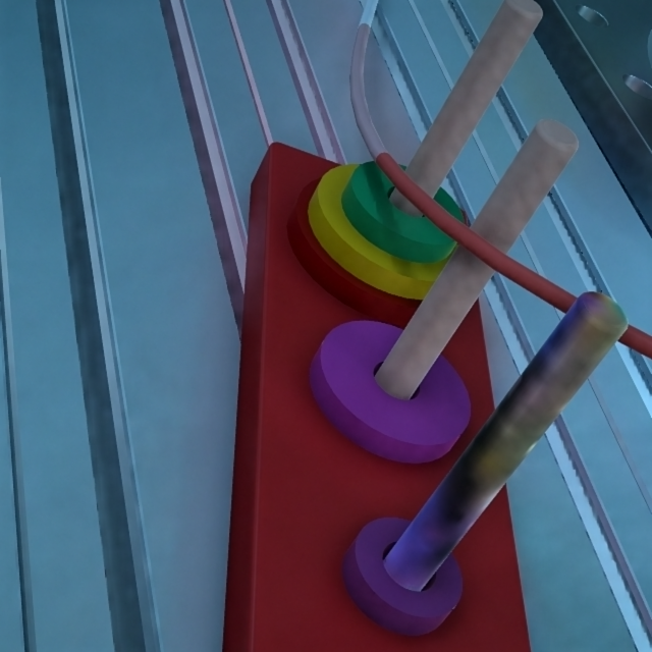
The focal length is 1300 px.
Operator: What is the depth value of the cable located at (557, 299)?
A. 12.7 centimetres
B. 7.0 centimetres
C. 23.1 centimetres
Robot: C.
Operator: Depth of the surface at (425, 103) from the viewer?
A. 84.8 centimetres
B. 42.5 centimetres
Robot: B.
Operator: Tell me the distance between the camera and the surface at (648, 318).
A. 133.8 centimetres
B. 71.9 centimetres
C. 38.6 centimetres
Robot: C.
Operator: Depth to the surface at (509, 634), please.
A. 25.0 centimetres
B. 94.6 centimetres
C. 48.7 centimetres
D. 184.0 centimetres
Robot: A.
